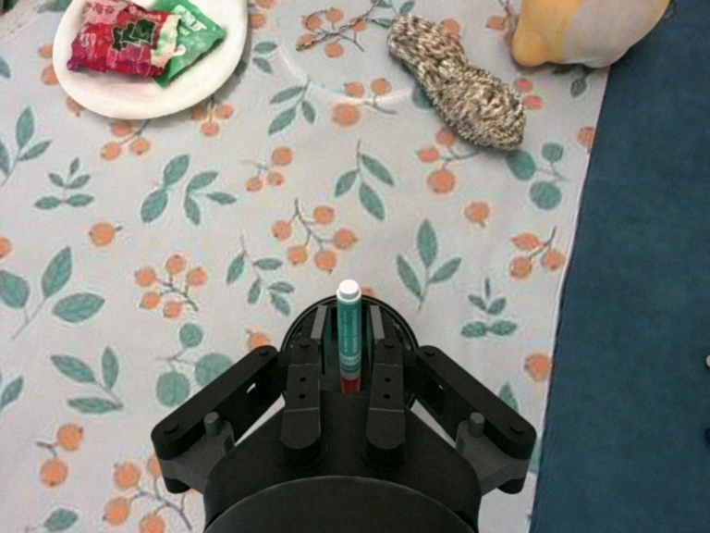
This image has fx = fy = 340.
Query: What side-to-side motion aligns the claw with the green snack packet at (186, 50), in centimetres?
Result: My estimate is 18 cm to the left.
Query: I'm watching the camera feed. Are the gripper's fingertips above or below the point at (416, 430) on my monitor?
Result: In the shot, the gripper's fingertips are above the point at (416, 430).
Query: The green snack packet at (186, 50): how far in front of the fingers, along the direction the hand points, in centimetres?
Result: About 26 cm, forward only.
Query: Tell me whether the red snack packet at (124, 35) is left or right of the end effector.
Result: Hmm, left.
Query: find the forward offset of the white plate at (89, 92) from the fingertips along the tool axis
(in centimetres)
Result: 23 cm forward.
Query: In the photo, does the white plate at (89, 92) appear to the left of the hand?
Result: Yep
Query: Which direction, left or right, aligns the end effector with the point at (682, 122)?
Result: Right!
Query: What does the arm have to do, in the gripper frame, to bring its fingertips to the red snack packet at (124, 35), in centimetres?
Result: Shift 24 cm to the left, 20 cm up and 25 cm forward.
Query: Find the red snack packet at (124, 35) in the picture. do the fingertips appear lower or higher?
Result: In the picture, the fingertips appear lower than the red snack packet at (124, 35).
